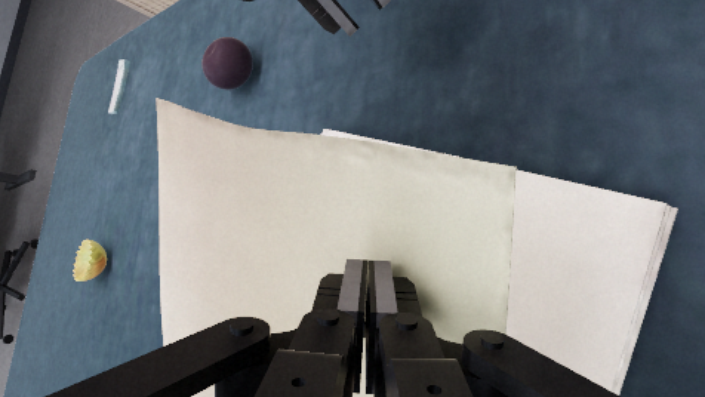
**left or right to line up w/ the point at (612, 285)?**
right

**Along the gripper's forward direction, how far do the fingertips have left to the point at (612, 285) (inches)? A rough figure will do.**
2 in

